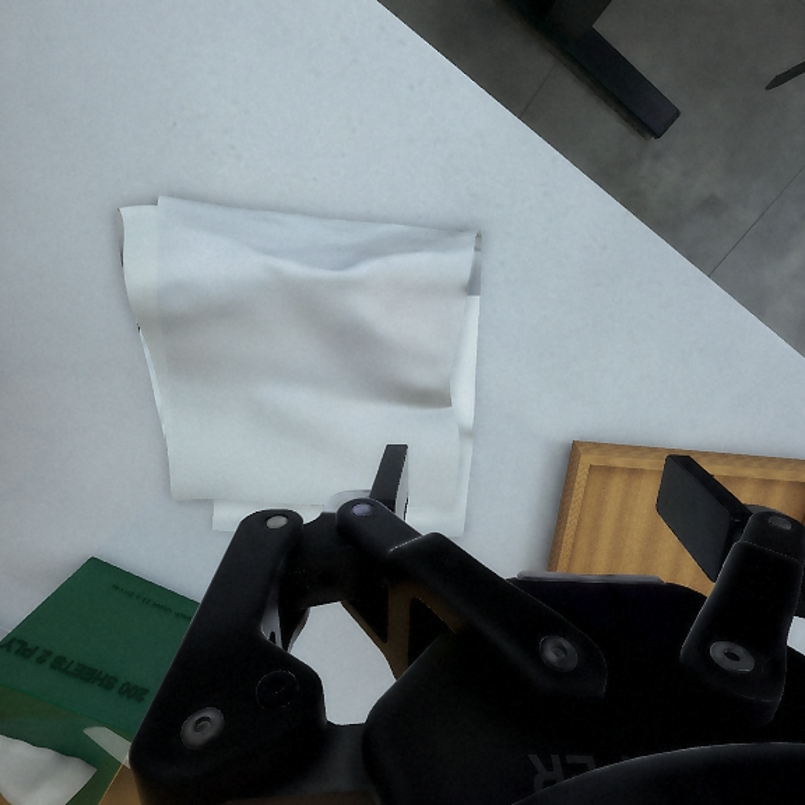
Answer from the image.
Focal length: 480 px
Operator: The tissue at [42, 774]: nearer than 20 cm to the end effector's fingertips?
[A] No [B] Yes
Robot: A
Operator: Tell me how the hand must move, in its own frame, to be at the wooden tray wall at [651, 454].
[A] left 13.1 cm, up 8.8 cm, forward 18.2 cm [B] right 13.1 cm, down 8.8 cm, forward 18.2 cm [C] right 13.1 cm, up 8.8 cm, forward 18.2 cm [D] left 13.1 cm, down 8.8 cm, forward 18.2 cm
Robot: B
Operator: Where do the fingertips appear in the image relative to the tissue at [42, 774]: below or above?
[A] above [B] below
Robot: A
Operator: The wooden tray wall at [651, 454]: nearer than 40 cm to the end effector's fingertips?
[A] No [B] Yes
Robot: B
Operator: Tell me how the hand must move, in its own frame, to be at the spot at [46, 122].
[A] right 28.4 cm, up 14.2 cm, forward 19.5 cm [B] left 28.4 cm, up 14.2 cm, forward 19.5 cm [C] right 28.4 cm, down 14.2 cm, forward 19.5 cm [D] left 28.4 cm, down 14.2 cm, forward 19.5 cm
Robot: B
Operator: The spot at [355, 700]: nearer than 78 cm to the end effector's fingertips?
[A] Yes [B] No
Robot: A
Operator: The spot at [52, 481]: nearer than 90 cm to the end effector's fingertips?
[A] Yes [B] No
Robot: A
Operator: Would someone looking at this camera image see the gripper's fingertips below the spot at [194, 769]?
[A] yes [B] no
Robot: B
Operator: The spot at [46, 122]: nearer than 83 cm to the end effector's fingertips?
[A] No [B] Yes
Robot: B
